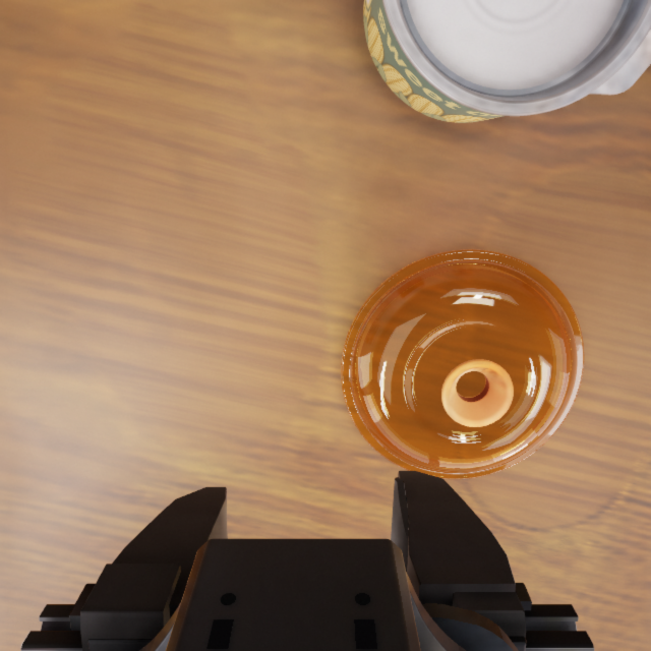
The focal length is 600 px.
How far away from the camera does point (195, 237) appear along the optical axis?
205 mm

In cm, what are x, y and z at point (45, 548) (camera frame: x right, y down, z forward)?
(-11.2, 8.9, 23.9)

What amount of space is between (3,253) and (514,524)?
21.6cm

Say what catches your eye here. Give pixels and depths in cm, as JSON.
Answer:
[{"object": "clear orange cover", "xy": [433, 361], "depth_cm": 20.2}]

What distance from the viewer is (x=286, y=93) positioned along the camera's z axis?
0.193m

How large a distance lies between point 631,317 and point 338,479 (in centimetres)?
12.4

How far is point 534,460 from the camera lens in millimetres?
231

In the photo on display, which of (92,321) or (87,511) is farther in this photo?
(87,511)

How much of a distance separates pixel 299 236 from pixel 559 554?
0.546 feet

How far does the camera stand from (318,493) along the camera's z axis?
0.234 metres

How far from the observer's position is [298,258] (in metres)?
0.208

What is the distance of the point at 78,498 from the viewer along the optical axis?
23.3cm

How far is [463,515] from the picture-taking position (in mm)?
126

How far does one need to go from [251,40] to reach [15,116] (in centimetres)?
8.1

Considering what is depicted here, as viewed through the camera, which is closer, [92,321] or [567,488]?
[92,321]

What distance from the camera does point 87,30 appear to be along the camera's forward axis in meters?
0.187

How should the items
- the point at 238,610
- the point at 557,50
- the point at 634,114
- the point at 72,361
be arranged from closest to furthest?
the point at 238,610, the point at 557,50, the point at 634,114, the point at 72,361

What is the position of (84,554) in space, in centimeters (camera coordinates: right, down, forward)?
(-9.7, 9.2, 24.0)
